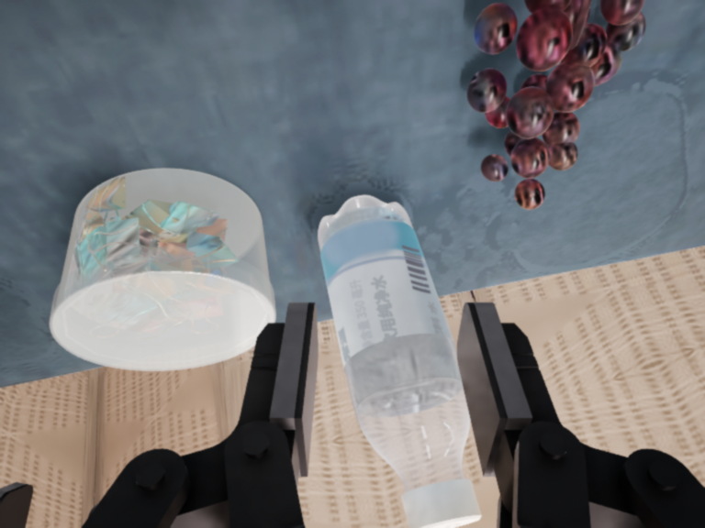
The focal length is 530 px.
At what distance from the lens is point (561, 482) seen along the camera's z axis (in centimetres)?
9.6

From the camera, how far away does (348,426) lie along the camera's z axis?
0.92 m

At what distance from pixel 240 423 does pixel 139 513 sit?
0.085ft

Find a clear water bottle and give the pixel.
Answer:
[398,388]

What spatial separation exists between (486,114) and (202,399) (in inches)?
33.43

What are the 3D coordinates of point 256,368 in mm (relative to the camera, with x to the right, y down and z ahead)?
(-22, 24, 123)

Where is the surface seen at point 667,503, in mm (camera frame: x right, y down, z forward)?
(55, 42, 93)

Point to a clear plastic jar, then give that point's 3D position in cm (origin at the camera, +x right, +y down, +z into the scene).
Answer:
(195, 195), at (-7.3, -3.2, 25.1)

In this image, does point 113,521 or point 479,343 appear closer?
point 113,521

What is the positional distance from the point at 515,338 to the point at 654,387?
875 millimetres

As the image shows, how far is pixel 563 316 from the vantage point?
993mm

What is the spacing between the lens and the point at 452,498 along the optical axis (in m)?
0.21

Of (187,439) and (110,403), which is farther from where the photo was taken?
(110,403)

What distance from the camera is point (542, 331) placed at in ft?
3.31

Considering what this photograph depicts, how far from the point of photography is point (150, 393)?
3.629ft

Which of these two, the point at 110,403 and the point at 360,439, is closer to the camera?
the point at 360,439

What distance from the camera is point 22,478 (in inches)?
39.47

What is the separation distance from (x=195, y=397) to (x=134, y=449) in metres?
0.24

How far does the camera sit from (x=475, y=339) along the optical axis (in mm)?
128
